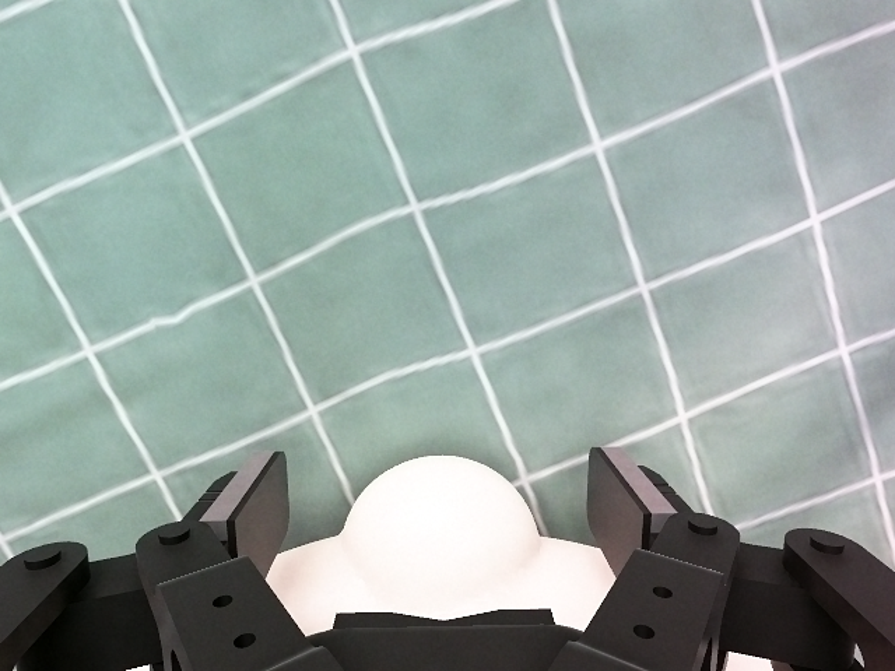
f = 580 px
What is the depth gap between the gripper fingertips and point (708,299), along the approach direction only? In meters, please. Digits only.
0.010
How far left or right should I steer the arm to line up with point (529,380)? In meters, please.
0.025 to the right
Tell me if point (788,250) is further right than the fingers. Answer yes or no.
yes
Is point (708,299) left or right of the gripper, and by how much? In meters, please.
0.071 to the right
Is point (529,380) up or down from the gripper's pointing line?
up
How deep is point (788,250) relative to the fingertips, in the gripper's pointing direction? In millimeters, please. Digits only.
11
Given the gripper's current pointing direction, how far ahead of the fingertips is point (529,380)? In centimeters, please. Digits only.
1.0
